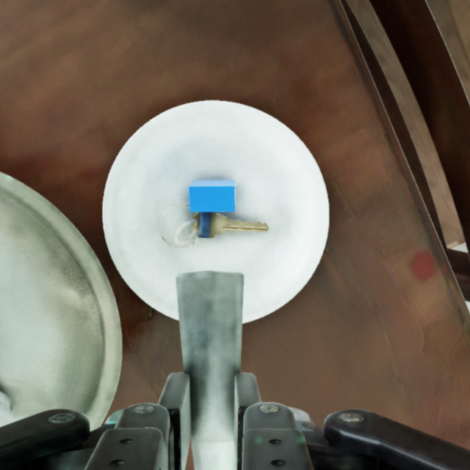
How far should the jaws open to grab the blue toy brick near (220,202)?
A) 1.8 centimeters B) 4.6 centimeters C) 2.8 centimeters
=> C
How far apart are the key near (205,222) and the blue toy brick near (220,202) in real space, point to point?
A) 3.4 centimeters B) 5.0 centimeters C) 2.3 centimeters
=> C
